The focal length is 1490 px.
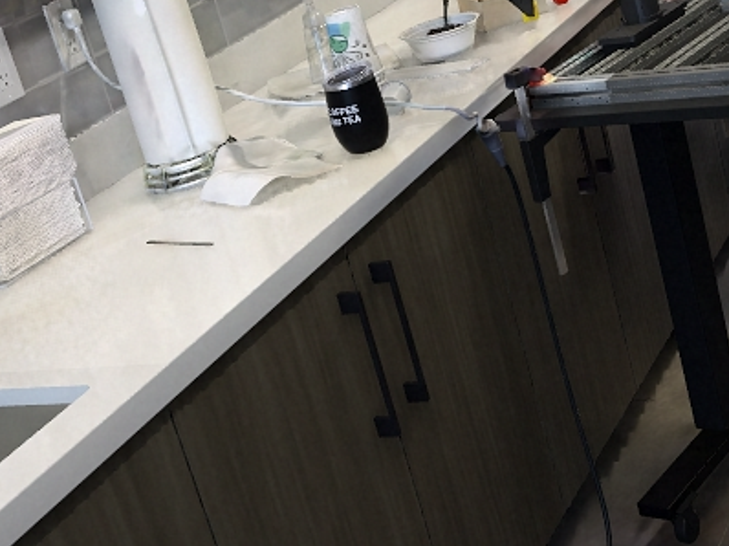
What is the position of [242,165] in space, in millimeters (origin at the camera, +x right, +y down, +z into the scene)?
(-190, -167, 2313)

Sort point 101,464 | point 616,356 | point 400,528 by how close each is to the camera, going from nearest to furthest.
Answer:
point 101,464 → point 400,528 → point 616,356

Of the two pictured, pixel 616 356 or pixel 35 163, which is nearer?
pixel 35 163

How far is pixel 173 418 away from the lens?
1670 mm

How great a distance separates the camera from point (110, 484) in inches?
61.73

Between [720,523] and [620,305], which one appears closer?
[720,523]

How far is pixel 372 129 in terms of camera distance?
2.23 meters

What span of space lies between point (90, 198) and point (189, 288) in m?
0.65

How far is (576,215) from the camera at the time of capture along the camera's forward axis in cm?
276.9

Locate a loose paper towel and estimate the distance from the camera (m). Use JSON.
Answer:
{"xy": [229, 174], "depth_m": 2.237}

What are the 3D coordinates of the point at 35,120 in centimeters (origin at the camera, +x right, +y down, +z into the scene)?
(-49.7, -23.1, 224.1)

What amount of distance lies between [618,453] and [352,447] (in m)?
1.11

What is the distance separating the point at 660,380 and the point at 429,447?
1.17m

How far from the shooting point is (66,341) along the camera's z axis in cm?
181.3

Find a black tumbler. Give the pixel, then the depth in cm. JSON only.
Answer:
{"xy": [369, 114], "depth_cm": 221.7}

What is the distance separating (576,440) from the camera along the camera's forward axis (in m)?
2.69

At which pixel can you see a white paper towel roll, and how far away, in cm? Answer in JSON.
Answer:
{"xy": [152, 6], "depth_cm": 226.5}

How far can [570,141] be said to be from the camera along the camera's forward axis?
2772 millimetres

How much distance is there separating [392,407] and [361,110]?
46.2 centimetres

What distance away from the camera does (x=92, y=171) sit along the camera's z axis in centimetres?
247.4
